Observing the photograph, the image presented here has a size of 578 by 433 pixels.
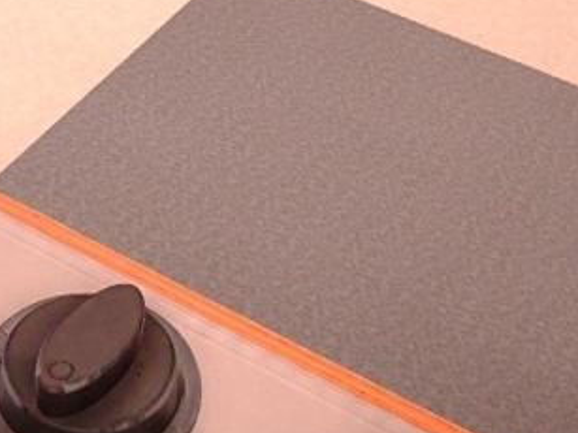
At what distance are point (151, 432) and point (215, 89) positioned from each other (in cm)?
99.9

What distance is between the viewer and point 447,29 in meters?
1.406

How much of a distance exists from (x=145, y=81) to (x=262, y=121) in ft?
0.508

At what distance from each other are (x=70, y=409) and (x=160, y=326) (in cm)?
3.6

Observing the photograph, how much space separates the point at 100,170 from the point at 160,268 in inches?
6.08

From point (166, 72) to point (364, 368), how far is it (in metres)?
0.476

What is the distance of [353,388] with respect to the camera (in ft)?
0.931

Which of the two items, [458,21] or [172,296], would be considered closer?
[172,296]

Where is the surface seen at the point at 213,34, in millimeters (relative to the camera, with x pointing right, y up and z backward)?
(-101, 243, -1294)

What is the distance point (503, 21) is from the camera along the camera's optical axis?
1.446m

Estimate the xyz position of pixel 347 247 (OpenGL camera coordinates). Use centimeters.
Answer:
(6.2, -3.3, -106.6)

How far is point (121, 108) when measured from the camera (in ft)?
3.793

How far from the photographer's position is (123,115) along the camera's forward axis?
1147 mm

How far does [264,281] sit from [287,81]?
0.341 metres

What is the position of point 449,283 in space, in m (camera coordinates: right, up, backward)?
(0.168, -0.070, -1.058)

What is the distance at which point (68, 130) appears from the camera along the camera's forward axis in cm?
111.1

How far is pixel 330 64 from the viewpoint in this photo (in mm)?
1294

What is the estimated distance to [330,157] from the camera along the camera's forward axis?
116.4 cm

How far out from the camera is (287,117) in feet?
3.941
